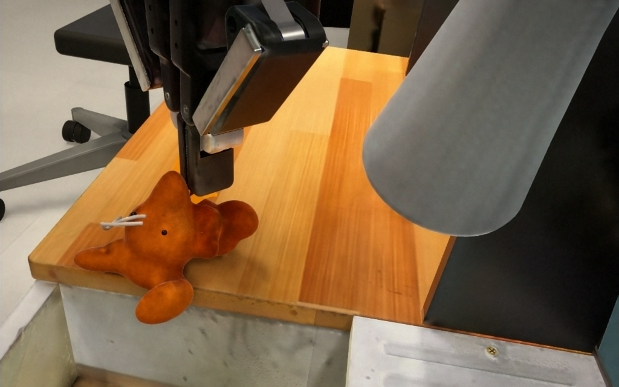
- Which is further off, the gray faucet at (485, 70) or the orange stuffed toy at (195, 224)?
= orange stuffed toy
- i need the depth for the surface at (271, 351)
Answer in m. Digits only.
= 0.282
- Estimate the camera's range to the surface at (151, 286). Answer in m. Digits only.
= 0.246
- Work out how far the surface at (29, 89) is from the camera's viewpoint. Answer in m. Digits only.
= 1.725
